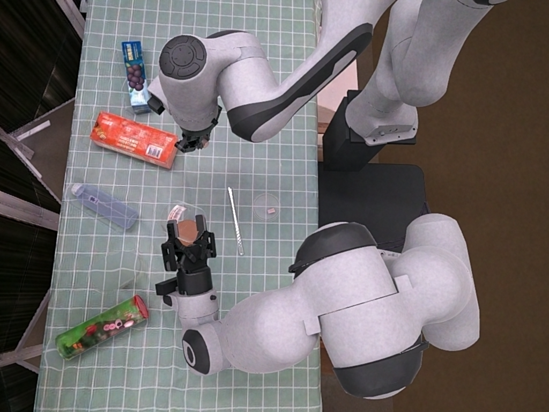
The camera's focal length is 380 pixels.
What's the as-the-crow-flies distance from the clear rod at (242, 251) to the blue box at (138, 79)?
roughly 57.2 centimetres
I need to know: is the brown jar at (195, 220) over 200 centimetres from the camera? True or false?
false
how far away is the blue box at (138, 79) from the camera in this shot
roughly 109.1 centimetres
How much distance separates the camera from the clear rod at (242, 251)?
roughly 103.7 centimetres
